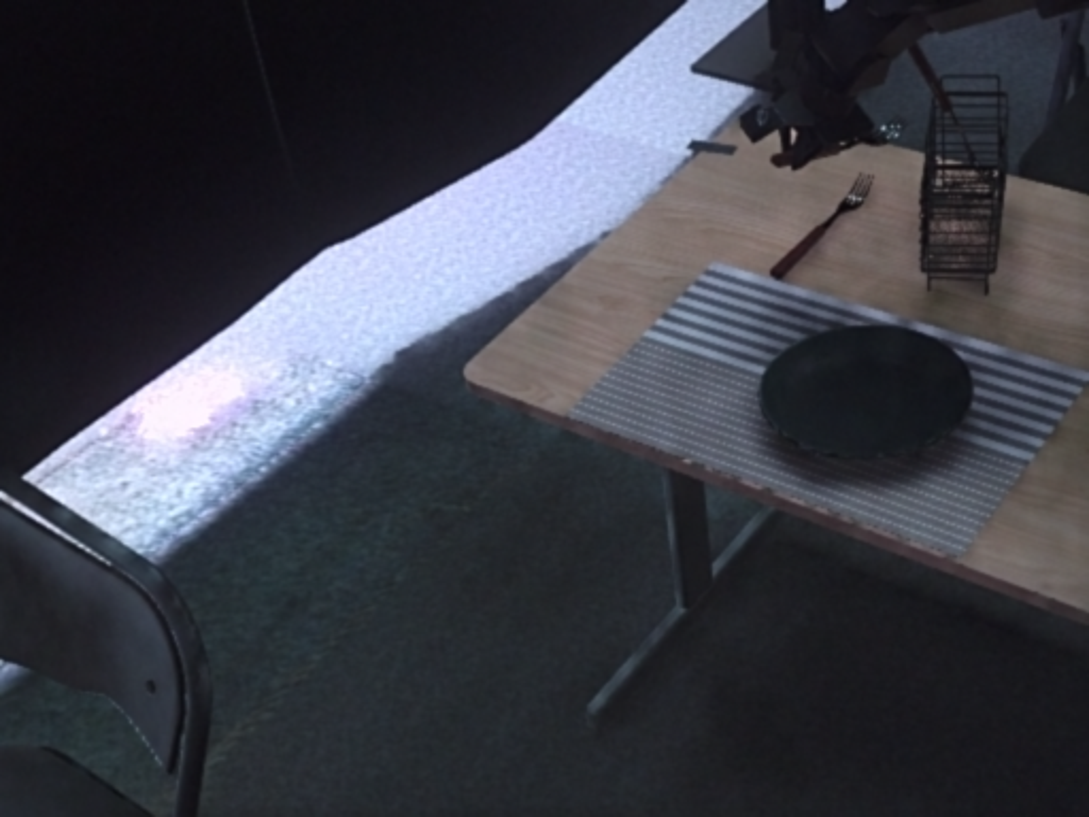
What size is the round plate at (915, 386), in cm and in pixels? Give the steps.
Physical span ≈ 21.4 cm
Edges: (757, 392), (973, 392)
Span in pixels = 973 - 757 = 216 px
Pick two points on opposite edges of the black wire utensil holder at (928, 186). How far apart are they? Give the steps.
Physical span ≈ 8.8 cm
Edges: (921, 178), (1005, 187)
Span in pixels = √((1005 - 921)² + (187 - 178)²) = 84 px
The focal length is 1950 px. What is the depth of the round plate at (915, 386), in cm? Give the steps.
Distance = focal length · physical span / span in pixels = 1950 · 21.4 / 216 = 193.2 cm
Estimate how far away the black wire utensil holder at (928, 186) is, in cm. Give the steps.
Distance = focal length · physical span / span in pixels = 1950 · 8.8 / 84 = 204.3 cm
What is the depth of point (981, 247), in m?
2.157
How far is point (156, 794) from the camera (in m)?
2.497
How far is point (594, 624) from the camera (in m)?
2.633
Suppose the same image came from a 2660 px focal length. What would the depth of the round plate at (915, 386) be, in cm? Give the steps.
Distance = focal length · physical span / span in pixels = 2660 · 21.4 / 216 = 263.5 cm
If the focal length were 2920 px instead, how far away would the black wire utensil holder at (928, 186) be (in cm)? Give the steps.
Distance = focal length · physical span / span in pixels = 2920 · 8.8 / 84 = 305.9 cm
